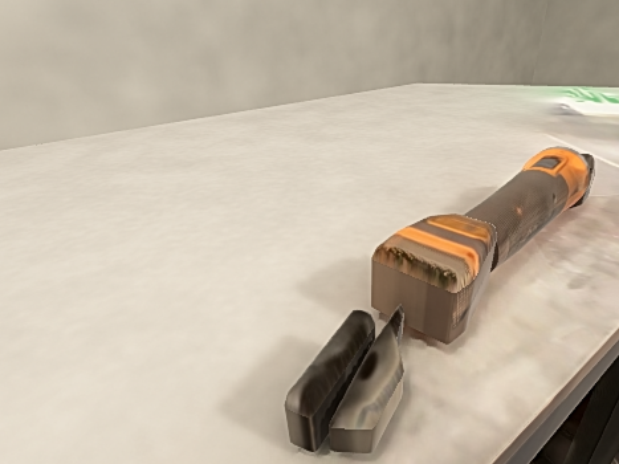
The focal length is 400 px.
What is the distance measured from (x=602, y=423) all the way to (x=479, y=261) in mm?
549

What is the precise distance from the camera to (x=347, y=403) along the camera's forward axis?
0.18 m

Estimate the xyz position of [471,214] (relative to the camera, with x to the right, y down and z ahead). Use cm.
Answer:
(12.6, -1.4, 30.2)

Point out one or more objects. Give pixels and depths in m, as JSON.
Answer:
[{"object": "angle grinder", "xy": [447, 248], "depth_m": 0.250}]

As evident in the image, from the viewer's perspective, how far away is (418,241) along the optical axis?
0.854ft

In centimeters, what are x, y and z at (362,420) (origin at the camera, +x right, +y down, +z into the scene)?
(2.5, 8.7, 17.8)

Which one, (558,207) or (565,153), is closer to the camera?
(558,207)

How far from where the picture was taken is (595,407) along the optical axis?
22.74 inches

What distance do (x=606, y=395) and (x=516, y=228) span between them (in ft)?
1.51

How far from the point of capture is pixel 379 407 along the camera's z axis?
0.604ft

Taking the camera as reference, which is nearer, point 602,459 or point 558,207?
point 558,207

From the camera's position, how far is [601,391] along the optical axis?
0.56 metres

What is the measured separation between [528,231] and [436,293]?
0.14 m

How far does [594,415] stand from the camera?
58.1 cm

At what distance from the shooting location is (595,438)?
1.899ft

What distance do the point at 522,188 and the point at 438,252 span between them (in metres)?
0.15

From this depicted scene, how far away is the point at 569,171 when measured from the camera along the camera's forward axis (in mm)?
375

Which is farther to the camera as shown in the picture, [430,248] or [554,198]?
[554,198]
